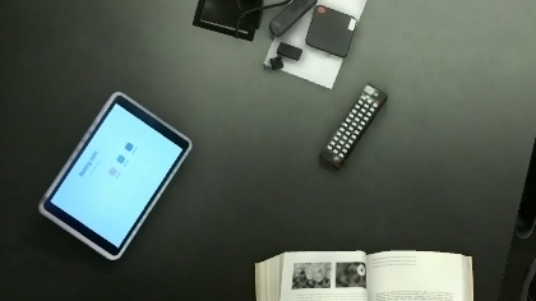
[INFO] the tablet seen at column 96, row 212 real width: 17 centimeters
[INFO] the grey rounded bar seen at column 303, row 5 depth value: 462 centimeters
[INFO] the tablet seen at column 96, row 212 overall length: 26 centimeters
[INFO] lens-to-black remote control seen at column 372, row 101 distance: 456 centimeters
